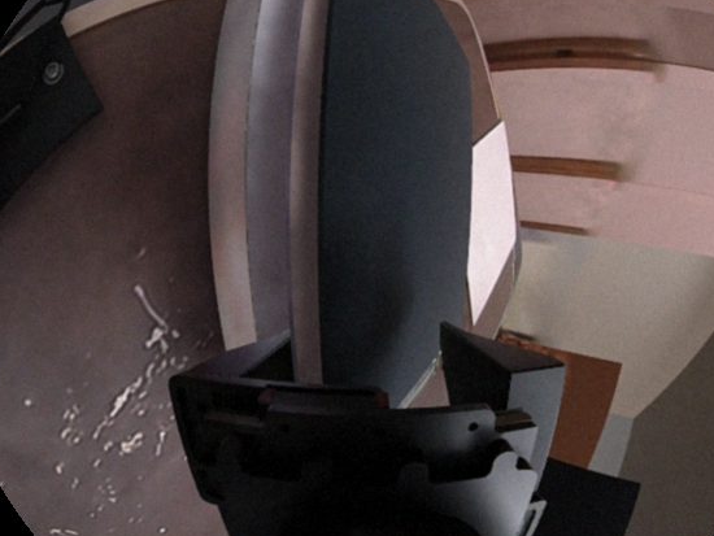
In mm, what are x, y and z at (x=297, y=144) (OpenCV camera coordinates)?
(-21, -43, 97)

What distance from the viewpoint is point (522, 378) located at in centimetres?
7.1

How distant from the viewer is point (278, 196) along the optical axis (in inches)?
5.89

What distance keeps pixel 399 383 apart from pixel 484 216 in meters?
0.45

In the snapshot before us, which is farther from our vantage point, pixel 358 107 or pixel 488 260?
pixel 488 260

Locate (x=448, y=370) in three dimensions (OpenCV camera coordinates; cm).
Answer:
(4.2, 4.8, 12.9)

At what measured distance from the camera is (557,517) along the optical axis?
0.28 meters

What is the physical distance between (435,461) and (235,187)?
14.8 centimetres

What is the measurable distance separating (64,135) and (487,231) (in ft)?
2.00

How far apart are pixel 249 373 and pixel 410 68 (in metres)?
0.16

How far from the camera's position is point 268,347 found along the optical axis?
0.340 feet

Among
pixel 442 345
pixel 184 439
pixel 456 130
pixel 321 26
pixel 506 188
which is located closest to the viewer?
pixel 184 439

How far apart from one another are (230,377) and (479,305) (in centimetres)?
57.5

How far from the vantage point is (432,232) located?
185 millimetres

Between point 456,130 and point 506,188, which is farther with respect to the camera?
point 506,188

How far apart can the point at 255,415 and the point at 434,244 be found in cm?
15.5

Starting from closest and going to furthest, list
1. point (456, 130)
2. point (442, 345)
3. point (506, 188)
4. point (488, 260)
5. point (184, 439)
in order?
1. point (184, 439)
2. point (442, 345)
3. point (456, 130)
4. point (488, 260)
5. point (506, 188)

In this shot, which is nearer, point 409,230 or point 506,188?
point 409,230

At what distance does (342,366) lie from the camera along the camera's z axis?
0.11m

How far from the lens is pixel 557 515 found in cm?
28.2

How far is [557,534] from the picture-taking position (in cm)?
25.8

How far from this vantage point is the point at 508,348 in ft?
0.30

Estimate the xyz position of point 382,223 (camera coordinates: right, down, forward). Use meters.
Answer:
(0.011, -0.019, 0.126)
